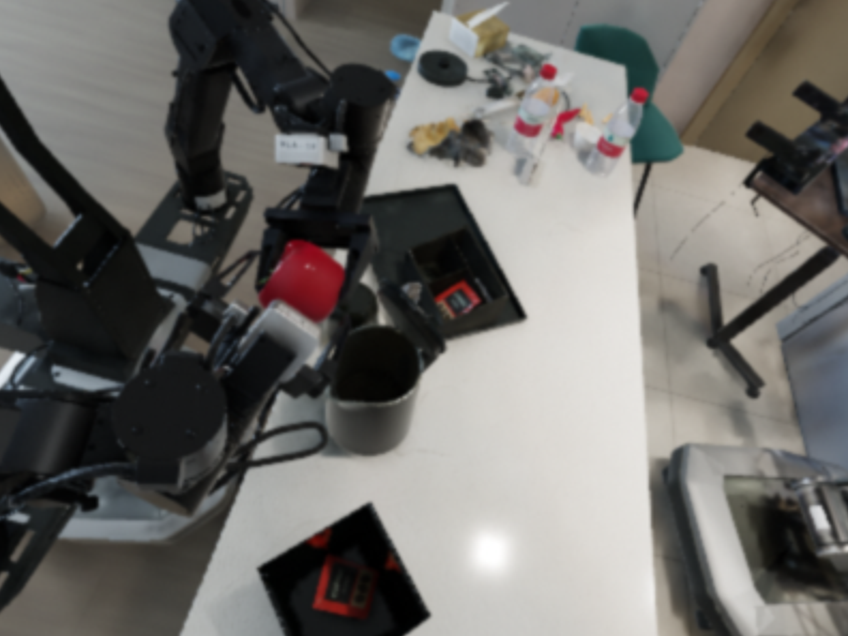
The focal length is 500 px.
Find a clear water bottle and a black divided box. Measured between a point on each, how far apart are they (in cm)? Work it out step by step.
Clear water bottle: pixel (630, 120), depth ≈ 105.3 cm
Black divided box: pixel (450, 260), depth ≈ 91.0 cm
Offset across the image ≈ 49.4 cm
Depth offset = 105.3 − 91.0 = 14.3 cm
Total distance = √(offset across the image² + depth offset²) = √(49.4² + 14.3²) = 51.4 cm
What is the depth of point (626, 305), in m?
0.983
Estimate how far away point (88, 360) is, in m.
0.738
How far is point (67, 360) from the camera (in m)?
0.742
